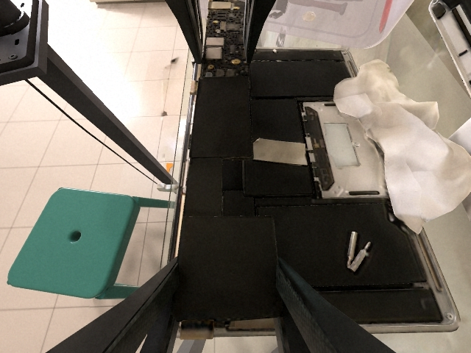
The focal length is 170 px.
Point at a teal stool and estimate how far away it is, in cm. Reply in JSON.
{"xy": [54, 257], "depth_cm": 51.7}
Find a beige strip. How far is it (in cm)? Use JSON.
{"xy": [280, 151], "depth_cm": 16.6}
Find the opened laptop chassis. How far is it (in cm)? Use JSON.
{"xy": [248, 290], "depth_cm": 7.5}
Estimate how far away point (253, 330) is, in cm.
11.3
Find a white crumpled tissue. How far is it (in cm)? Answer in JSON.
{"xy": [419, 182], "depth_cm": 14.1}
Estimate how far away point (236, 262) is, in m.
0.08
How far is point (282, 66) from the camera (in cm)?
21.7
